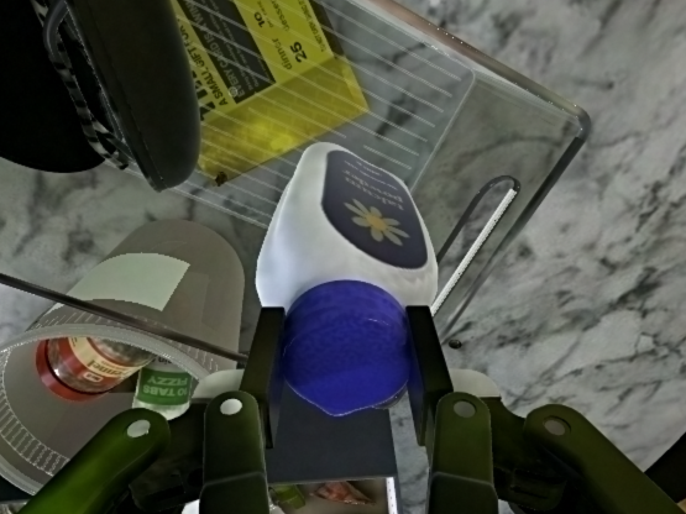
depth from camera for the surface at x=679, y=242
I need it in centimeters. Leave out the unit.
33.5
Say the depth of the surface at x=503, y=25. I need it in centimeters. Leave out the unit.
26.5
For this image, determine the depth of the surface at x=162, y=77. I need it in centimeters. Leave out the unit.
17.5
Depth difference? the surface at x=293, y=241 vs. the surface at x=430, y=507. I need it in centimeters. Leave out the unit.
7.4
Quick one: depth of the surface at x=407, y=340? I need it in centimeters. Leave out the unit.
13.5
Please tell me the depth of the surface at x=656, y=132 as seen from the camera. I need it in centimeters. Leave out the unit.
29.7
